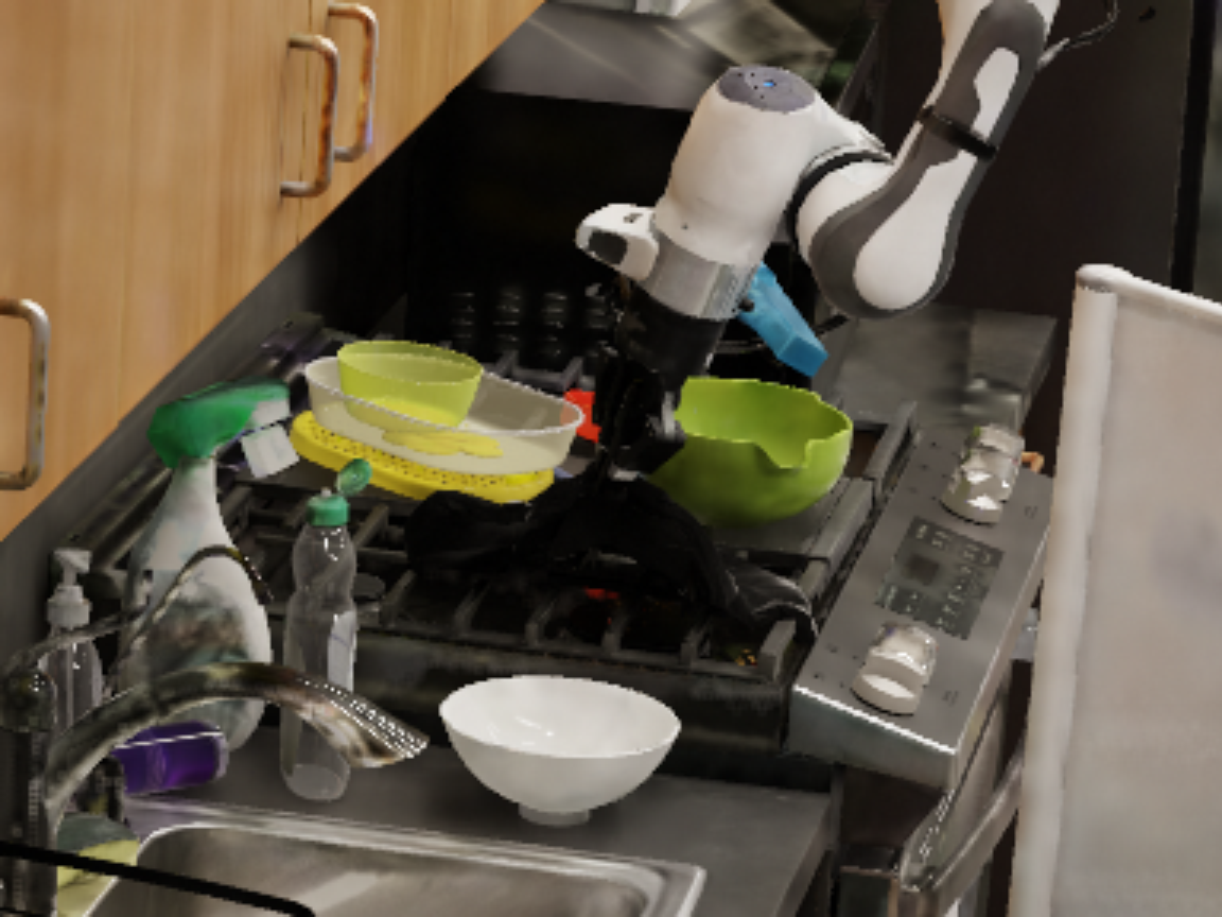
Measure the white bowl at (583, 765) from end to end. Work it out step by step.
Physical span ≈ 14.9 cm
Opposite edges: (458, 751), (665, 751)
Apparent span = 665 - 458 = 207 px
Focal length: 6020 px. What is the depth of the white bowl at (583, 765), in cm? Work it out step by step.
Depth = focal length * physical span / apparent span = 6020 * 14.9 / 207 = 433.3 cm
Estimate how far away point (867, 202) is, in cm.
431.9
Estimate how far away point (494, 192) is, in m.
5.271
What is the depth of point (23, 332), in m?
3.269
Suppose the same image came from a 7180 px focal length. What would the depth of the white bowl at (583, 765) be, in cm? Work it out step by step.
Depth = focal length * physical span / apparent span = 7180 * 14.9 / 207 = 516.8 cm
